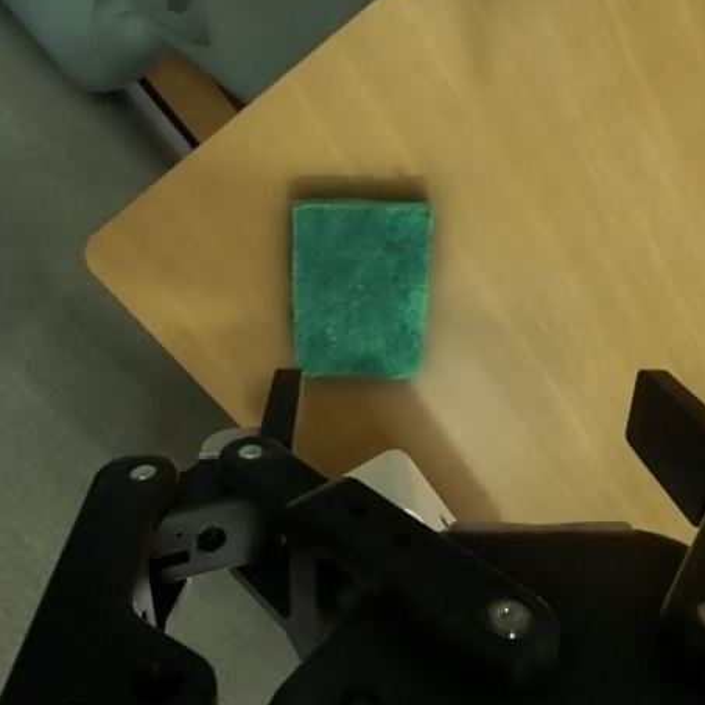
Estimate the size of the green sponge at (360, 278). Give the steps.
Actual span: about 8.3 cm
Edge pixels: (359, 376), (362, 199)
Span in pixels = sqrt((362 - 359)^2 + (376 - 199)^2) = 177 px
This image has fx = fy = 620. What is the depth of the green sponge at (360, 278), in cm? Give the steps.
Distance = focal length * actual span / span in pixels = 620 * 8.3 / 177 = 29.1 cm
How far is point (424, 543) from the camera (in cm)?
8.6
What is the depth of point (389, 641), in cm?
7.8
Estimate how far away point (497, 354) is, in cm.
30.9
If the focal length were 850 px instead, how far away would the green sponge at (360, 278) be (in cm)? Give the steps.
Distance = focal length * actual span / span in pixels = 850 * 8.3 / 177 = 39.9 cm
